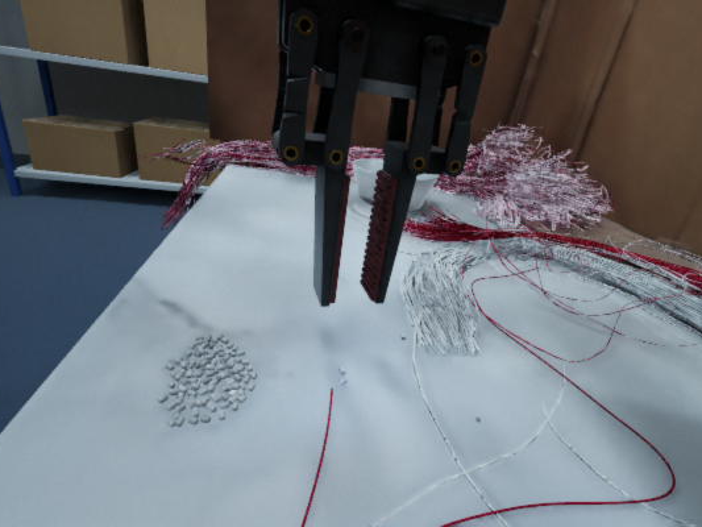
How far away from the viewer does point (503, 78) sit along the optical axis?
78.5 centimetres

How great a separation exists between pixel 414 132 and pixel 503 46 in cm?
76.3

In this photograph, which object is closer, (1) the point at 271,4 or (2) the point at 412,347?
(2) the point at 412,347

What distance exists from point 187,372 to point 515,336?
0.673 ft

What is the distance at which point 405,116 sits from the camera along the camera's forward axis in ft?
0.629

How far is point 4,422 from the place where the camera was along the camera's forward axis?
800 millimetres

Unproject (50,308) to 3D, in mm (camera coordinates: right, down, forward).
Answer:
(-907, 139, 1159)

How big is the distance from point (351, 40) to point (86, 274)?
1541 mm

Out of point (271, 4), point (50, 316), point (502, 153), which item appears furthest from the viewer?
point (50, 316)

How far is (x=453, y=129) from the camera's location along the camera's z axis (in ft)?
0.563

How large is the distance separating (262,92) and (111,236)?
1256 mm

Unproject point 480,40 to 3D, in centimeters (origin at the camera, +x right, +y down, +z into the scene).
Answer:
(5.6, -9.7, 16.1)

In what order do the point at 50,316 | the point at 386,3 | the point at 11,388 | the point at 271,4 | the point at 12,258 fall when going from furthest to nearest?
the point at 12,258, the point at 50,316, the point at 11,388, the point at 271,4, the point at 386,3

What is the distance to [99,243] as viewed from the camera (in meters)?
1.593

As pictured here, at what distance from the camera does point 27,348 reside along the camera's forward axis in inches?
39.32

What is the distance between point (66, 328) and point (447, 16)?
4.241 ft

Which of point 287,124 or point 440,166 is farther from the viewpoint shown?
point 440,166

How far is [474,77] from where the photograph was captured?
16.3 centimetres

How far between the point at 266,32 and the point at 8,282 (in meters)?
1.205

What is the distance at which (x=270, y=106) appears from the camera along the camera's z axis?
2.601 ft

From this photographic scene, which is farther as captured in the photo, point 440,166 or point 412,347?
point 412,347

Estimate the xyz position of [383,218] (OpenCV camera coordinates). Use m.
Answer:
(0.017, -0.023, 0.194)

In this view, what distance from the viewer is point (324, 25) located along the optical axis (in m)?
0.143
